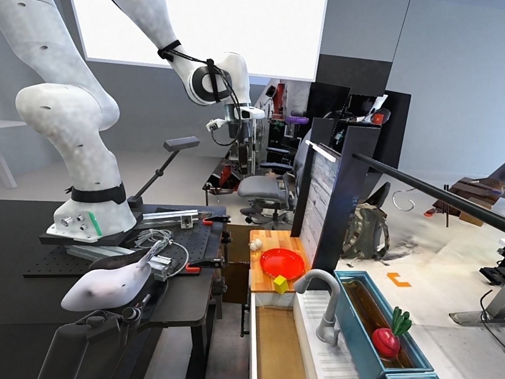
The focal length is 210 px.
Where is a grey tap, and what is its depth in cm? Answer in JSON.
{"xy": [297, 286], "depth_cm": 59.1}
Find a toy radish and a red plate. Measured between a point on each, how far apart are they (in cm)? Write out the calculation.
Toy radish: at (389, 341), depth ≈ 44.9 cm
Red plate: at (291, 264), depth ≈ 88.2 cm
Gap across the image ≈ 16.2 cm
Depth gap = 88.2 − 44.9 = 43.3 cm
Total distance = √(gap across the image² + depth gap²) = √(16.2² + 43.3²) = 46.2 cm
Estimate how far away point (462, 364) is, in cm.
114.4
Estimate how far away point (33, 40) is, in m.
0.429
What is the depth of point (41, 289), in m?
0.534
